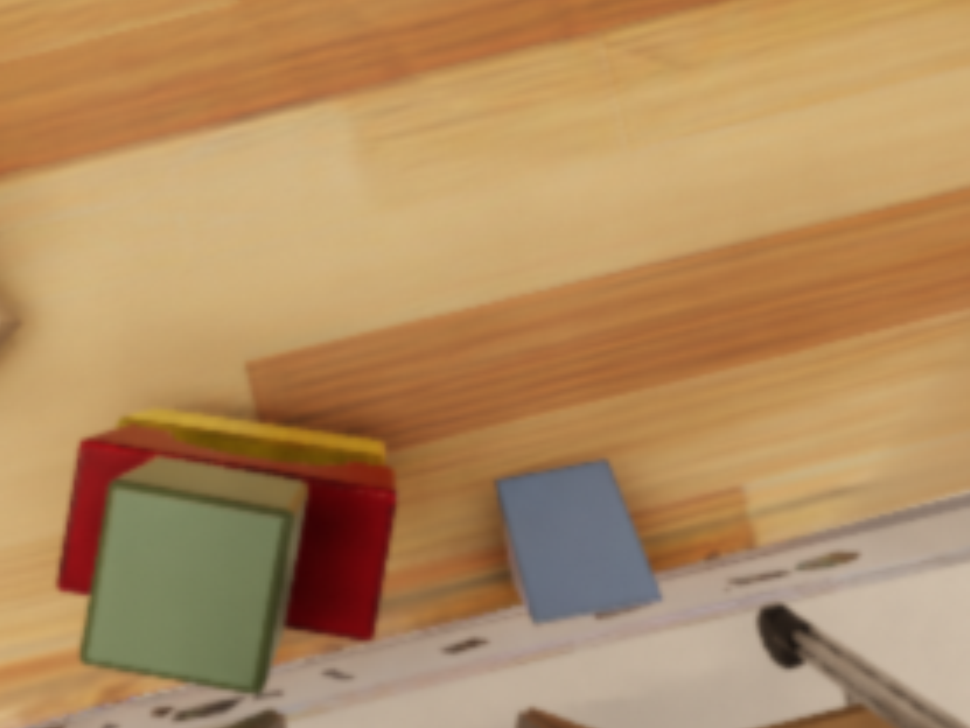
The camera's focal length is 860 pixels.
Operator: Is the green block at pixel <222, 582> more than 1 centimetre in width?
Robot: Yes.
